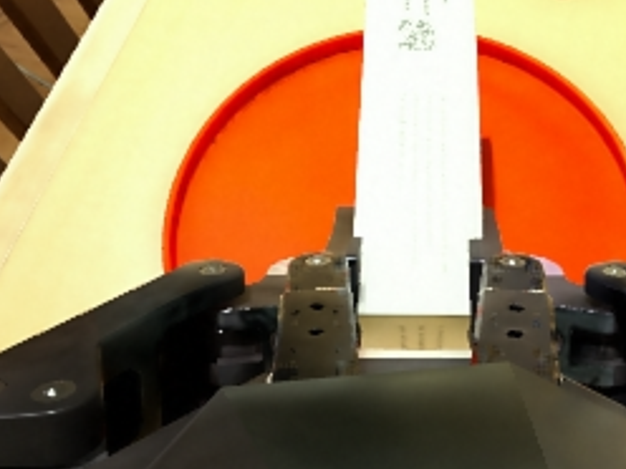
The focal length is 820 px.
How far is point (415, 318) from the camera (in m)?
0.172
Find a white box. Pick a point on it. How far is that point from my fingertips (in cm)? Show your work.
Where the fingertips would meet: pixel (415, 247), depth ≈ 20.5 cm
White box: pixel (440, 157), depth ≈ 19.0 cm
Forward = object depth - fingertip depth = 19.0 - 20.5 = -1.5 cm
Right of the fingertips ≈ 0.6 cm
Down from the fingertips ≈ -2.3 cm
Total distance = √(forward² + right² + down²) = √((-1.5)² + 0.6² + (-2.3)²) = 2.8 cm
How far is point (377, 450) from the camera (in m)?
0.062
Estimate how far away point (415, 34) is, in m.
0.208
